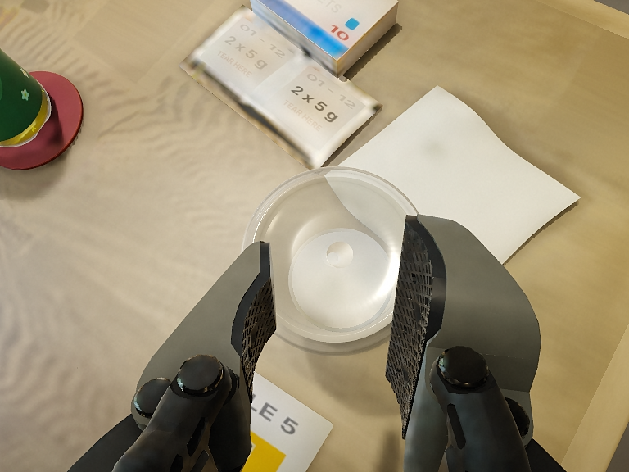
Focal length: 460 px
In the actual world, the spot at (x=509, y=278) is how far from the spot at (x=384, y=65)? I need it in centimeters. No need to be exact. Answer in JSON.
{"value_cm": 32}

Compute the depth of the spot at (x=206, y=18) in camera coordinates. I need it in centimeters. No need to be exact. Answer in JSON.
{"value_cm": 39}

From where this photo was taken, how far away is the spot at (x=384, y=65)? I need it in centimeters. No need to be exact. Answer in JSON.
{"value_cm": 37}

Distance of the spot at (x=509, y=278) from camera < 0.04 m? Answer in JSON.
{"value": false}

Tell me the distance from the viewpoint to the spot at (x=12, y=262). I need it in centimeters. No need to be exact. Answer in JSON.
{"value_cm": 35}

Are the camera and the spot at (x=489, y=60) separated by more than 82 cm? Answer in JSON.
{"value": false}

